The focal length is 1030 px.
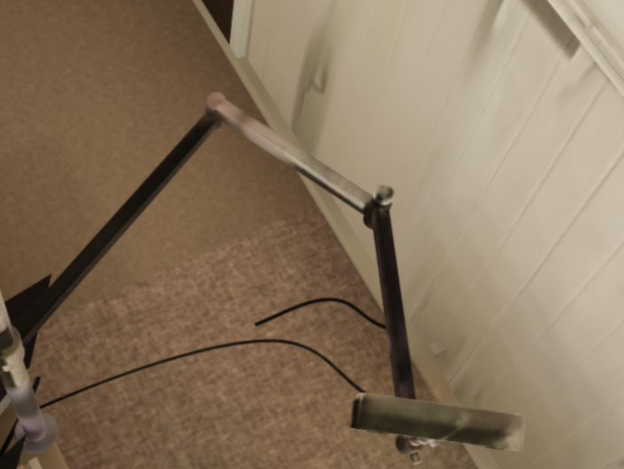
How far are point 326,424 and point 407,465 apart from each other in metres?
0.202

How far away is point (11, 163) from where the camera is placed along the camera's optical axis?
2577mm

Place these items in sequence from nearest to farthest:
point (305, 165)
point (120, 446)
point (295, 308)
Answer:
point (305, 165) < point (120, 446) < point (295, 308)

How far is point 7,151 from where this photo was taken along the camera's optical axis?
2.590 meters

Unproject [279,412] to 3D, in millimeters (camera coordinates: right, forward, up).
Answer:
(-74, 2379, -408)

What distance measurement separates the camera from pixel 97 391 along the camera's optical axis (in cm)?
234.4

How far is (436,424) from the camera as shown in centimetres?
104.1

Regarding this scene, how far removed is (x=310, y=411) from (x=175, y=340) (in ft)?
1.169

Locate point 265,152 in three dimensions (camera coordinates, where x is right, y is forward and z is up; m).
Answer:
(-0.121, 2.689, 0.213)

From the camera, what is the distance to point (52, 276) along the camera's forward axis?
2.455 metres

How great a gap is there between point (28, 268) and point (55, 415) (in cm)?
37.1

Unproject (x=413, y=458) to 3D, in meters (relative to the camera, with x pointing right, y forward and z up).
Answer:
(0.112, 1.164, -0.249)

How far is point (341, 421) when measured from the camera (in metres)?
2.390

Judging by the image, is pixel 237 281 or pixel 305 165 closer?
pixel 305 165

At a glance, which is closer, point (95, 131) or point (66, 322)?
point (66, 322)

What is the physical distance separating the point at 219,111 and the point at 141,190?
5.74 inches

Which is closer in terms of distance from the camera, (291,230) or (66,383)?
(66,383)

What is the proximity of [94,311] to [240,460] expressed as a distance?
0.493 metres

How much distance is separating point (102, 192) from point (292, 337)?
1.983 feet

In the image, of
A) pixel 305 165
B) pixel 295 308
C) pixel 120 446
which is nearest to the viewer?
pixel 305 165

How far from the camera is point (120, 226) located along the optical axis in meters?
1.263

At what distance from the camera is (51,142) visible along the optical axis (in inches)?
103.10

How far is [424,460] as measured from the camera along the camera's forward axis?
2.375m
